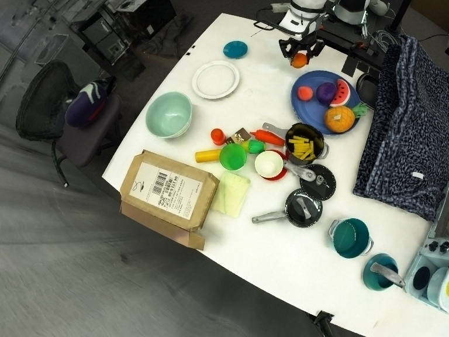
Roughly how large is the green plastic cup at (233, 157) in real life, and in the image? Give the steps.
Real size ≈ 8.0 cm
Endpoints: (219, 157), (246, 157)
Apparent size = 246 - 219 = 27 px
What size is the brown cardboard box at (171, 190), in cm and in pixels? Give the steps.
Real size ≈ 20.9 cm
Endpoints: (157, 232), (181, 162)
Apparent size = √((181 - 157)² + (232 - 162)²) = 74 px
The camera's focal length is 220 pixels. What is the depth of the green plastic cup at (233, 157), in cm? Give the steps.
Depth = focal length · real size / apparent size = 220 · 8.0 / 27 = 65.2 cm
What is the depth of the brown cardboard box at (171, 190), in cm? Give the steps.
Depth = focal length · real size / apparent size = 220 · 20.9 / 74 = 62.1 cm
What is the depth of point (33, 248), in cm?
43.5
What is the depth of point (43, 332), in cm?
22.2
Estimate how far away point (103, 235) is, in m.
0.851
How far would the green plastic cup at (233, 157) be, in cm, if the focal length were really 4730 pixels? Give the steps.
Depth = focal length · real size / apparent size = 4730 · 8.0 / 27 = 1401.5 cm
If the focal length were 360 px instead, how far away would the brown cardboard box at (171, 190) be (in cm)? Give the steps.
Depth = focal length · real size / apparent size = 360 · 20.9 / 74 = 101.7 cm
